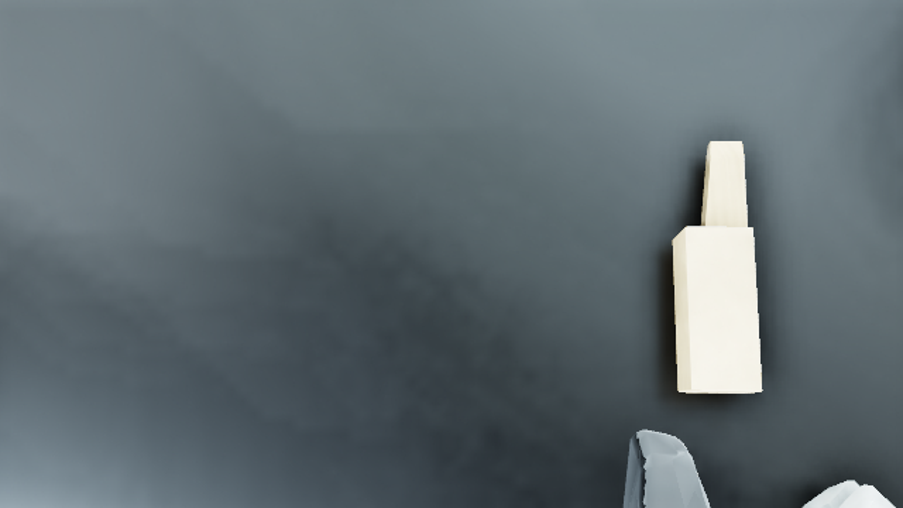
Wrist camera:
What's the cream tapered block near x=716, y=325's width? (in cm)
1.7 cm.

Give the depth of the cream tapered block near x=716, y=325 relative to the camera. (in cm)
16.1 cm.

